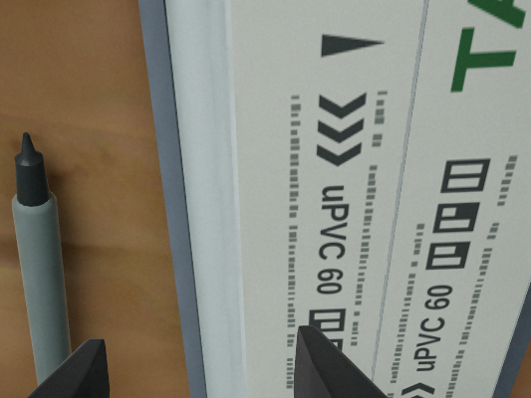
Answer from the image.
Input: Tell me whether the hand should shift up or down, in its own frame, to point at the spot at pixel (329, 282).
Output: Down
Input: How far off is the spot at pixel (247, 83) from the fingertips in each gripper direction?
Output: Right 0.9 cm; up 3.1 cm; forward 5.3 cm
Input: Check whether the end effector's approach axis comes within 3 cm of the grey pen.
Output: No
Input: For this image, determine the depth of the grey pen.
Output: Around 22.5 cm
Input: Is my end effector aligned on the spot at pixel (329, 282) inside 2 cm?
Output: No
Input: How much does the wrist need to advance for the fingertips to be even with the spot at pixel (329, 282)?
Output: Around 6.4 cm
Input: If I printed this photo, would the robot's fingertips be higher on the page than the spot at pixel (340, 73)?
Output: No
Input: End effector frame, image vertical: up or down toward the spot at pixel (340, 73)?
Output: Up
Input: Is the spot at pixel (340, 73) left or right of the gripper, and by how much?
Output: Right 2.9 cm
